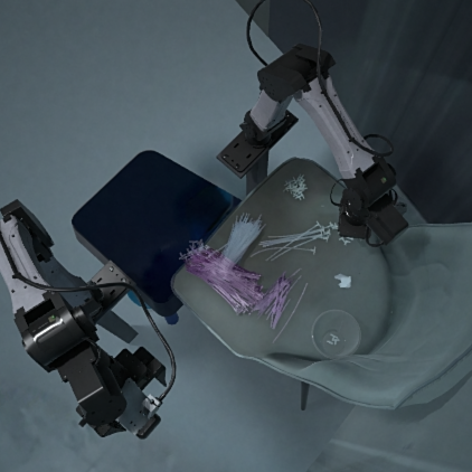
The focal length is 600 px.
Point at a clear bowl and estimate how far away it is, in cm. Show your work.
Pixel: (341, 318)
Opposite edges: (328, 310), (344, 357)
Span in pixels = sqrt((344 - 328)^2 + (357 - 310)^2) = 50 px
Physical span ≈ 11.1 cm
Depth = focal length * physical span / span in pixels = 600 * 11.1 / 50 = 133.2 cm
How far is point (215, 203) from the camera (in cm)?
150.3
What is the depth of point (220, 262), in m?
1.319
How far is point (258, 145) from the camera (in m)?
1.419
